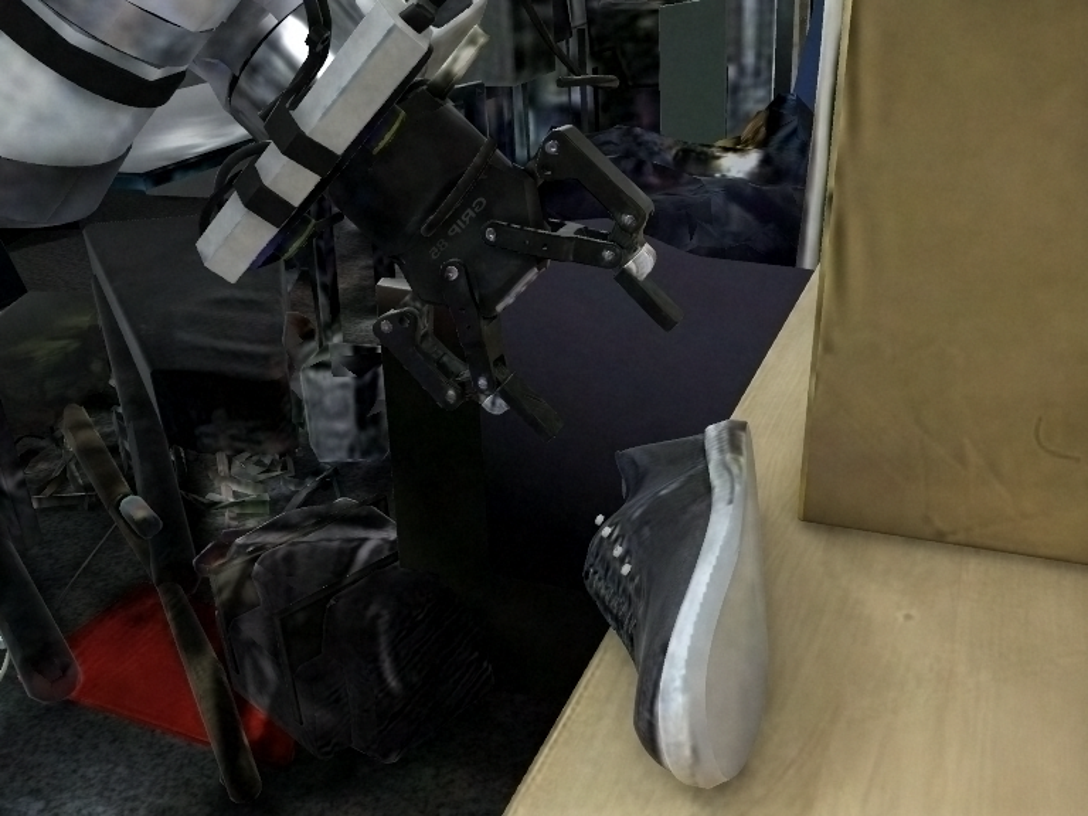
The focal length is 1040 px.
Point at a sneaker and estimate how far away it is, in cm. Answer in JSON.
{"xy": [660, 592], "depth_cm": 40.2}
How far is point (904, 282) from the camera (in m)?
0.486
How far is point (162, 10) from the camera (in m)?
0.393
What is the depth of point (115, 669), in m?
1.856
